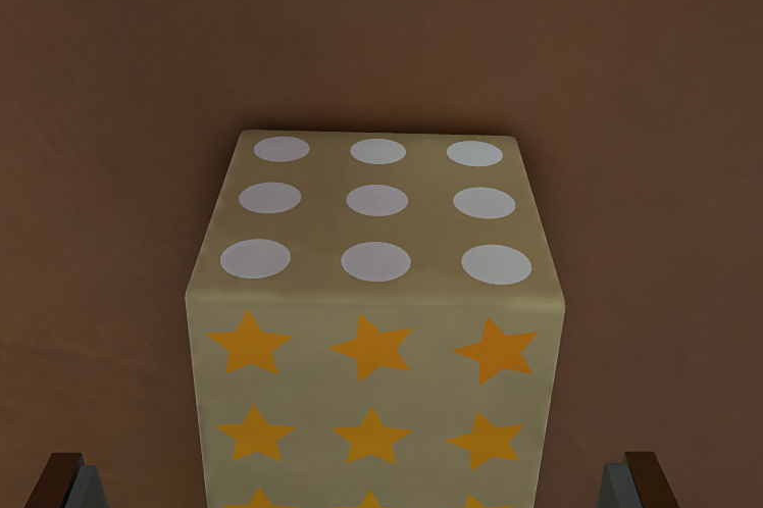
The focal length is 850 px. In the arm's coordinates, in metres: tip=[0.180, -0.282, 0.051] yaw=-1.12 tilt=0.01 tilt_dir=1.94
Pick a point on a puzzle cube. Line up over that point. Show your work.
Puzzle cube: at (367, 314)
Spot straight below the gripper: (355, 446)
Error right in the picture ≈ 0.002 m
Error up in the picture ≈ 0.025 m
Picture right, in the arm's axes = (cos(yaw), sin(yaw)) = (cos(-1.12), sin(-1.12)) = (0.436, -0.900)
Picture up, in the arm's axes = (-sin(yaw), cos(yaw)) = (0.900, 0.436)
Move = error right × picture right + error up × picture up = 0.002 × (0.436, -0.900) + 0.025 × (0.900, 0.436) = (0.023, 0.009) m
Target = tip + move = (0.180, -0.282) + (0.023, 0.009) = (0.203, -0.273) m
Length of the move = √(0.023² + 0.009²) = 0.025 m
Lined up before the move (within 0.02 m)? 0.025 ≥ 0.02, so no
